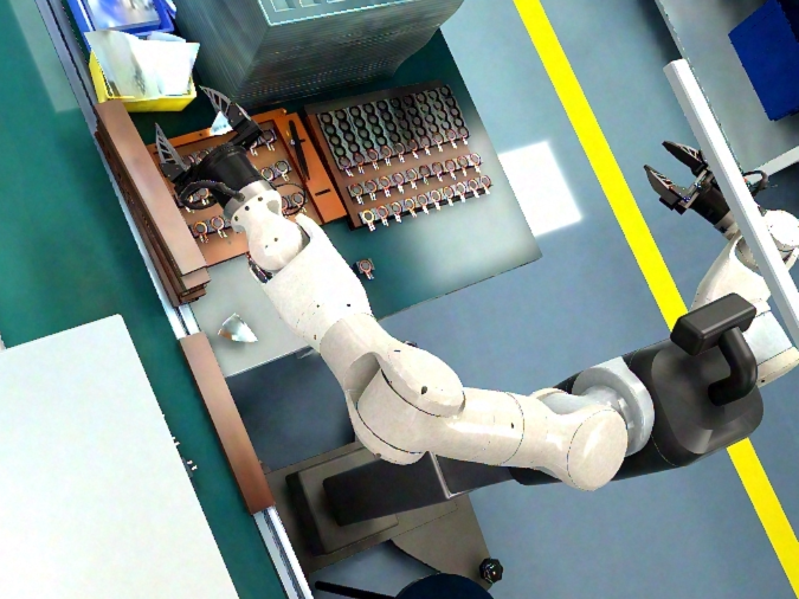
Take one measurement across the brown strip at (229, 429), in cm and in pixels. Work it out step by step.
Real span: about 30.5 cm
Edge pixels: (190, 335), (263, 509)
Span in the image = sqrt((263 - 190)^2 + (509 - 335)^2) = 189 px
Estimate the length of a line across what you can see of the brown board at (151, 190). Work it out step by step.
Real span: about 30.5 cm
Edge pixels: (105, 102), (194, 271)
Span in the image = sqrt((194 - 105)^2 + (271 - 102)^2) = 191 px
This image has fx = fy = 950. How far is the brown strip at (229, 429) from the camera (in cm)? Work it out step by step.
Depth = focal length * real span / span in the image = 950 * 30.5 / 189 = 153.3 cm
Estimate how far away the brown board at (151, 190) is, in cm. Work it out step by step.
Depth = focal length * real span / span in the image = 950 * 30.5 / 191 = 151.7 cm
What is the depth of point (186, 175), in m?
1.317
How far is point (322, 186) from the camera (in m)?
1.718
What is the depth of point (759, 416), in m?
1.337
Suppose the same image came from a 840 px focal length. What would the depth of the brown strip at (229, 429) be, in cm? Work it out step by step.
Depth = focal length * real span / span in the image = 840 * 30.5 / 189 = 135.6 cm
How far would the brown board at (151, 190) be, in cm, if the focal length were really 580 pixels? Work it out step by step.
Depth = focal length * real span / span in the image = 580 * 30.5 / 191 = 92.6 cm
